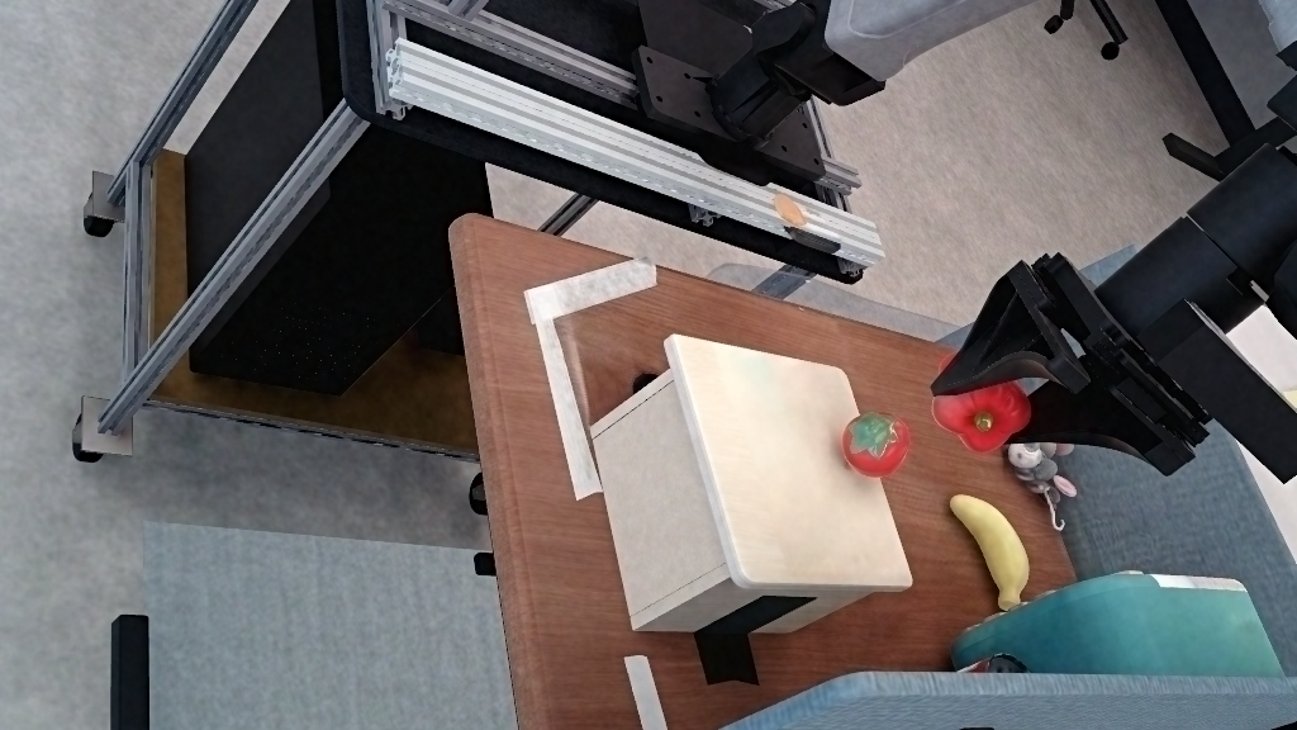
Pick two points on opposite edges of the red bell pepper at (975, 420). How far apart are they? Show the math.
Physical span ≈ 4.8 cm
Endpoints: (942, 427), (1030, 410)
Apparent span = √((1030 - 942)² + (427 - 410)²) = 90 px
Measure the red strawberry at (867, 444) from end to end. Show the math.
Physical span ≈ 4.0 cm
Endpoints: (841, 444), (909, 444)
Apparent span = 909 - 841 = 68 px
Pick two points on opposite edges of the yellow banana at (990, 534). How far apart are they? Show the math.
Physical span ≈ 8.2 cm
Endpoints: (972, 496), (1019, 593)
Apparent span = √((1019 - 972)² + (593 - 496)²) = 108 px
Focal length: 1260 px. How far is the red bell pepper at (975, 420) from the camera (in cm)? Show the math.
Distance = focal length · physical span / apparent span = 1260 · 4.8 / 90 = 67.2 cm
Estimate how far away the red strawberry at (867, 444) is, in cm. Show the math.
Distance = focal length · physical span / apparent span = 1260 · 4.0 / 68 = 74.1 cm
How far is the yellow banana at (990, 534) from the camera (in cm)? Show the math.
Distance = focal length · physical span / apparent span = 1260 · 8.2 / 108 = 95.7 cm
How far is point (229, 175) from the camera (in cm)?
119.6
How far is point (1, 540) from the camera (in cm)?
118.2
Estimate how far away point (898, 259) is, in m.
2.578
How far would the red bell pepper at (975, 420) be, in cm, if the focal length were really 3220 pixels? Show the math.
Distance = focal length · physical span / apparent span = 3220 · 4.8 / 90 = 171.7 cm
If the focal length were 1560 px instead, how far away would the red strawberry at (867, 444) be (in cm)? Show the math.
Distance = focal length · physical span / apparent span = 1560 · 4.0 / 68 = 91.8 cm
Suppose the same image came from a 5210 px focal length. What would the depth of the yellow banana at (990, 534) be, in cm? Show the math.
Distance = focal length · physical span / apparent span = 5210 · 8.2 / 108 = 395.6 cm
